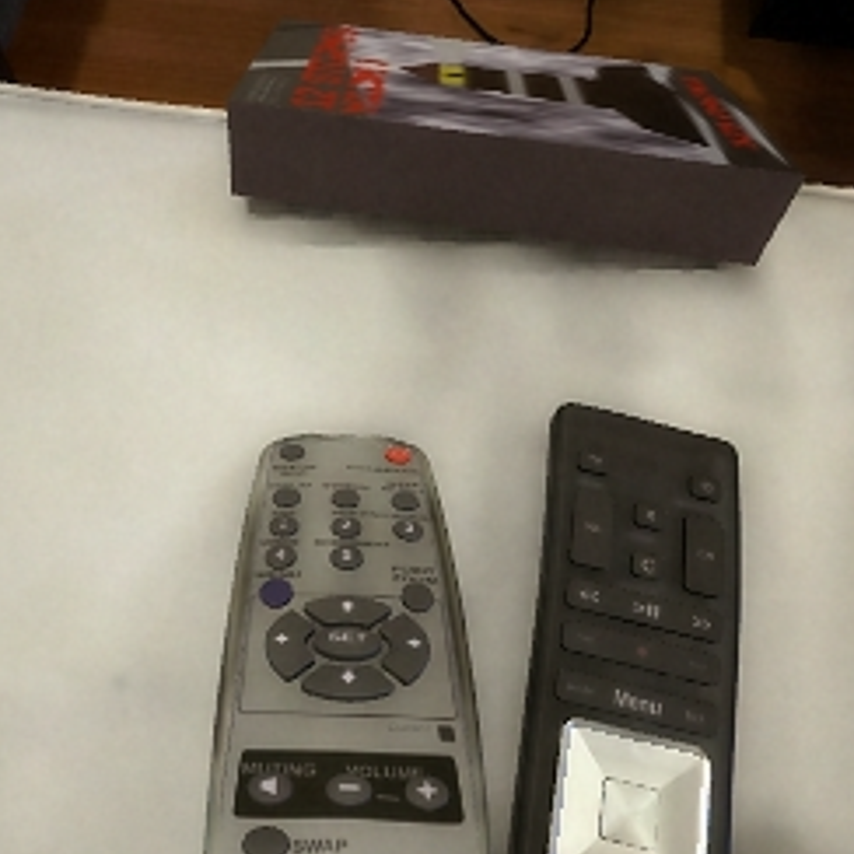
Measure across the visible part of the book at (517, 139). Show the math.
True span ≈ 17.0 cm
Edges: (228, 100), (804, 178)
Span in the image = √((804 - 228)² + (178 - 100)²) = 581 px
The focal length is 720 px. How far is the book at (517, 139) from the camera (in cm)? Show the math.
Depth = focal length × true span / span in the image = 720 × 17.0 / 581 = 21.1 cm
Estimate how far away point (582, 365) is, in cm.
21.9
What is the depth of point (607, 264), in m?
0.239
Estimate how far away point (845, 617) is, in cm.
19.1
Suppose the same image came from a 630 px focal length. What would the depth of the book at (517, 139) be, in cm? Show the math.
Depth = focal length × true span / span in the image = 630 × 17.0 / 581 = 18.4 cm
